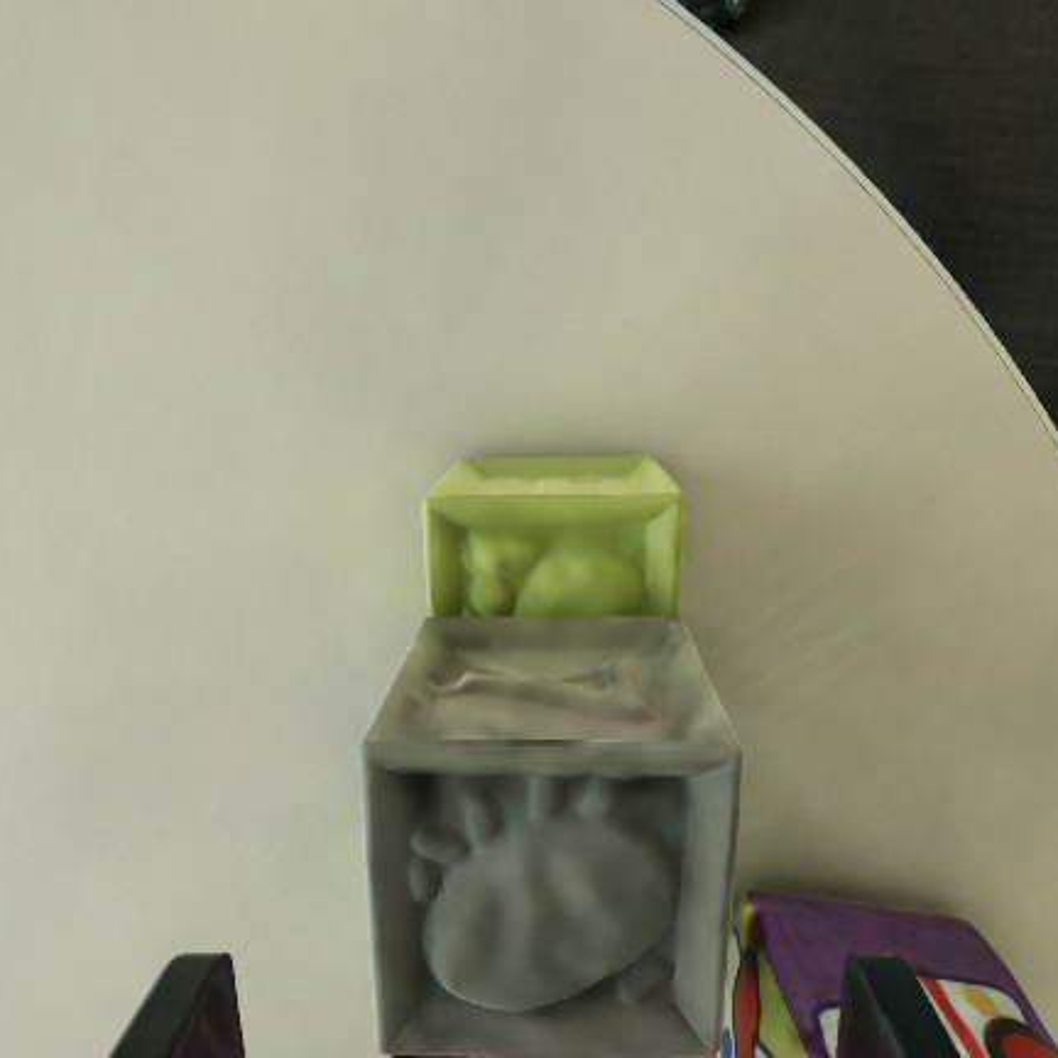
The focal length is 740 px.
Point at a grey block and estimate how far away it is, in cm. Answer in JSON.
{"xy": [486, 892], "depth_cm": 11.0}
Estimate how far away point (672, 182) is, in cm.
18.7
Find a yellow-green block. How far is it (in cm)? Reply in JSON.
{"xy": [481, 569], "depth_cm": 15.7}
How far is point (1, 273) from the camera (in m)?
0.192
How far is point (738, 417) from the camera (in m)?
0.202
